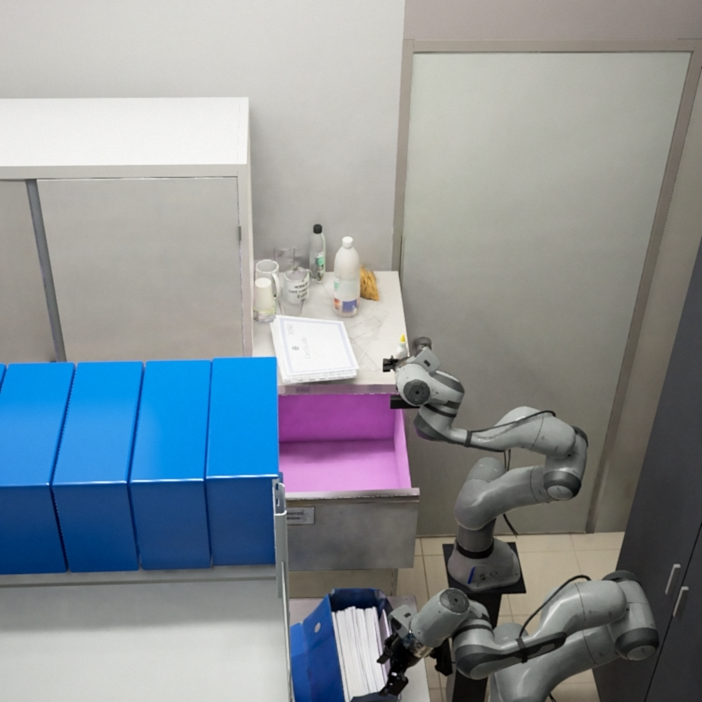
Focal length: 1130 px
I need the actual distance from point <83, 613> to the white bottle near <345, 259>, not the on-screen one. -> About 1.58 m
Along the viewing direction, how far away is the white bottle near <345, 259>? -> About 3.40 m
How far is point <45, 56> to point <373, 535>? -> About 1.64 m
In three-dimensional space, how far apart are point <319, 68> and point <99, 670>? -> About 1.91 m
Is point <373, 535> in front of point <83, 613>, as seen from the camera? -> No
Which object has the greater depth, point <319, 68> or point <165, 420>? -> Point <319, 68>
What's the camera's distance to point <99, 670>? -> About 2.01 m
